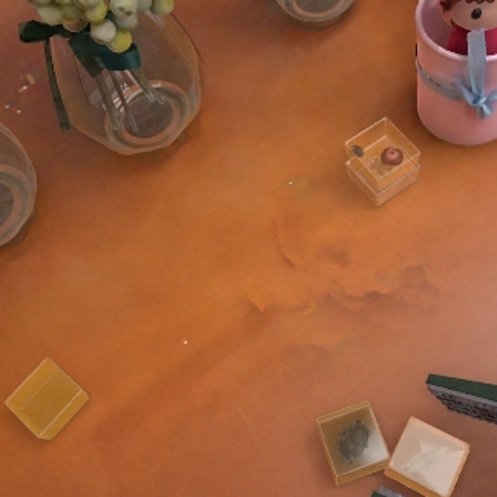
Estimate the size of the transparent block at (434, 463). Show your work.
Actual span ≈ 3.1 cm
Opposite edges: (396, 444), (458, 475)
Apparent span = √((458 - 396)² + (475 - 444)²) = 69 px
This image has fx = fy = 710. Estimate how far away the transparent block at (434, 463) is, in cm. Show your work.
Distance from the camera = focal length · actual span / apparent span = 710 · 3.1 / 69 = 31.9 cm
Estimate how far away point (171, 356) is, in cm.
38.7
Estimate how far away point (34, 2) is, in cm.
29.1
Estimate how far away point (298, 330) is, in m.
0.384
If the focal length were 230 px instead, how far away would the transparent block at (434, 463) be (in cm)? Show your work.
Distance from the camera = focal length · actual span / apparent span = 230 · 3.1 / 69 = 10.3 cm
